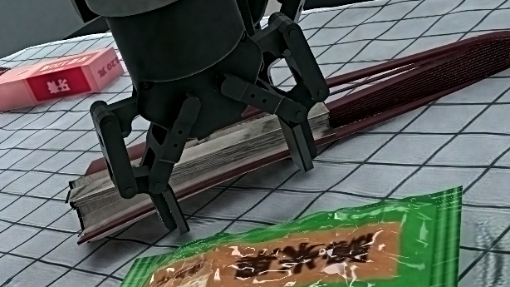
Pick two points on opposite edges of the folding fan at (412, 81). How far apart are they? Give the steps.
Real size ≈ 3.8 cm
Opposite edges: (403, 56), (422, 106)
Size in pixels = √((422 − 403)² + (106 − 56)²) = 53 px
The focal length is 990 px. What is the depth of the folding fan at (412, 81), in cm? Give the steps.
Depth = focal length × real size ÷ size in pixels = 990 × 3.8 ÷ 53 = 71.0 cm
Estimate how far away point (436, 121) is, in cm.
65.1
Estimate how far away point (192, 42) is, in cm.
55.5
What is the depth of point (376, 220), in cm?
50.9
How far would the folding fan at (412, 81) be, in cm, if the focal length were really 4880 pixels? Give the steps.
Depth = focal length × real size ÷ size in pixels = 4880 × 3.8 ÷ 53 = 349.9 cm
